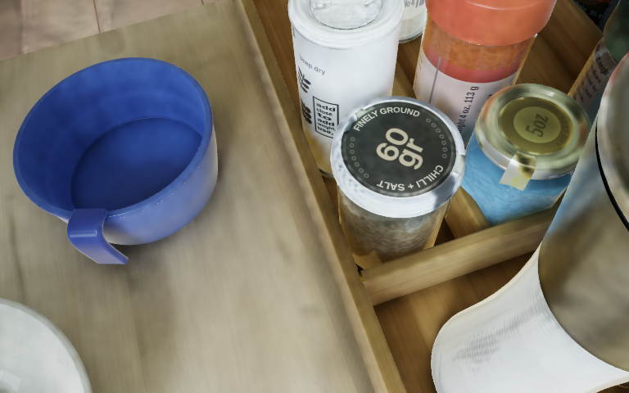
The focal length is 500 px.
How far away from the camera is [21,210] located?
1.018ft

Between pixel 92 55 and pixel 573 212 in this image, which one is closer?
pixel 573 212

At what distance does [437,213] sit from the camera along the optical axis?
8.39 inches

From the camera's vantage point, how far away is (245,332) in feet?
0.88

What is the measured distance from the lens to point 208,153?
10.83 inches

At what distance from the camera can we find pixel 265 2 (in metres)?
0.37

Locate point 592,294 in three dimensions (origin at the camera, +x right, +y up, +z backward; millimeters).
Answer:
(56, -20, -101)

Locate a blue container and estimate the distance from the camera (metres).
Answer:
[155, 142], 0.325 metres

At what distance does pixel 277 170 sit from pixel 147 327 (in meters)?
0.12

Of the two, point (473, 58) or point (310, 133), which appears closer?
point (473, 58)

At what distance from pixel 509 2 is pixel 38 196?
0.24 metres

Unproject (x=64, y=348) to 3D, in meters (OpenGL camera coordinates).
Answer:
(-0.106, -0.065, -0.214)

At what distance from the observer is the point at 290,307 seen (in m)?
0.27

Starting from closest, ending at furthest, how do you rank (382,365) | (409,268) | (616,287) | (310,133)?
(616,287)
(382,365)
(409,268)
(310,133)

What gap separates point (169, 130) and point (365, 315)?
0.19m

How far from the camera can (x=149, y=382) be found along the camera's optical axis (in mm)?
257

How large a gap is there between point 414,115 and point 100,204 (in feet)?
0.65

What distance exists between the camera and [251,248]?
29.0cm
